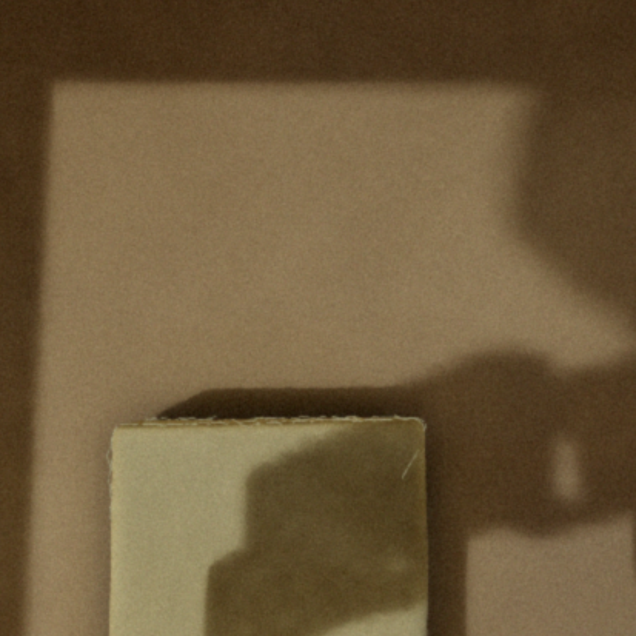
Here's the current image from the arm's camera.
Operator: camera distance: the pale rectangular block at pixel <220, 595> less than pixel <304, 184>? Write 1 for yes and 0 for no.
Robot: 1
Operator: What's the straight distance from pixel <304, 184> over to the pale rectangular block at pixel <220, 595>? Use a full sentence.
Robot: The real-world distance between pixel <304, 184> and the pale rectangular block at pixel <220, 595> is approximately 10.1 centimeters.
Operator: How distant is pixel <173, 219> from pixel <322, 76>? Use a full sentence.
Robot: The distance from pixel <322, 76> to pixel <173, 219> is 5.6 centimeters.
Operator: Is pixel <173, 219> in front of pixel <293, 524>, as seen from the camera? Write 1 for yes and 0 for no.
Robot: 0
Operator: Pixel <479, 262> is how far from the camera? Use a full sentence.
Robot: The distance between the lens and pixel <479, 262> is 15.9 centimeters.
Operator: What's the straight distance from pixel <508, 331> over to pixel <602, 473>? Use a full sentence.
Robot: Measured point to point, pixel <508, 331> and pixel <602, 473> are 4.2 centimeters apart.
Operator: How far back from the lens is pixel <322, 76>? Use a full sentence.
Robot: Looking through the camera, pixel <322, 76> is about 16.3 centimeters away.
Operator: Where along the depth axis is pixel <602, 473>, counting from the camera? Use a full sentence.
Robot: In this image, the depth of pixel <602, 473> is roughly 15.5 centimeters.
